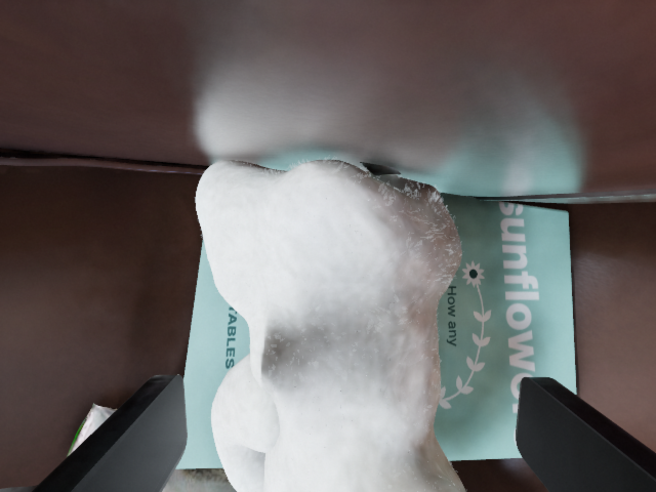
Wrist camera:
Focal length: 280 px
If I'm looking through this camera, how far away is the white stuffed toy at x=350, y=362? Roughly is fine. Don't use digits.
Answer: Three inches
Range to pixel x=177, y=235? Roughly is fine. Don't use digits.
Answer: Six inches
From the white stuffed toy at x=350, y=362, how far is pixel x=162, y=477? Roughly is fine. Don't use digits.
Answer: Two inches
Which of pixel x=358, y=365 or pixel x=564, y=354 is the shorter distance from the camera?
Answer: Pixel x=358, y=365
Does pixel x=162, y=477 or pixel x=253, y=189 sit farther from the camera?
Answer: Pixel x=253, y=189
